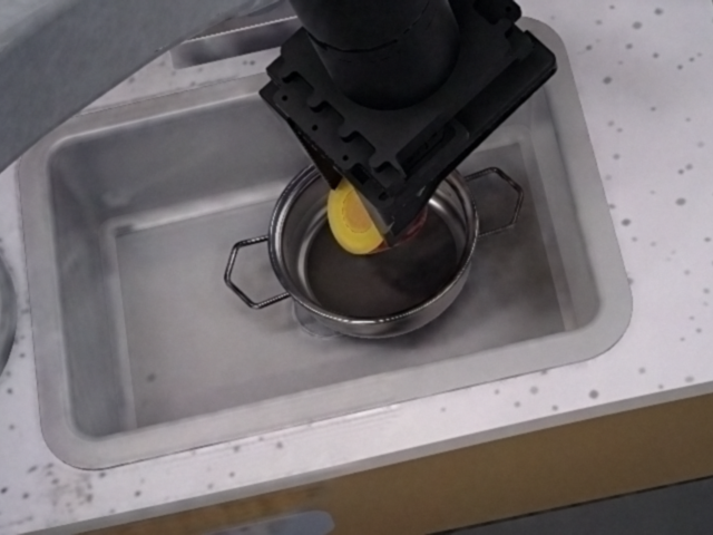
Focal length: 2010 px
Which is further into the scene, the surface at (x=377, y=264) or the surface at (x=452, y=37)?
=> The surface at (x=377, y=264).
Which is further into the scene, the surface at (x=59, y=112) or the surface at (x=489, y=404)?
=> The surface at (x=489, y=404).
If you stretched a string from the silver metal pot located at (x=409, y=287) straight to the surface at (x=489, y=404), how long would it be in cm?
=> Roughly 12 centimeters.
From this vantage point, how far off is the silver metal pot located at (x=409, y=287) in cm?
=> Roughly 96 centimeters.
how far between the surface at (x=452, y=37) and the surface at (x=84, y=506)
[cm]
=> Roughly 25 centimeters.
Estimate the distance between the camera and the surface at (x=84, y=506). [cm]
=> Roughly 85 centimeters.
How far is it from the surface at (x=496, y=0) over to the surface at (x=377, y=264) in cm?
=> Roughly 17 centimeters.
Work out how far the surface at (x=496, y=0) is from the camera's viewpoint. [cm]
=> Roughly 84 centimeters.
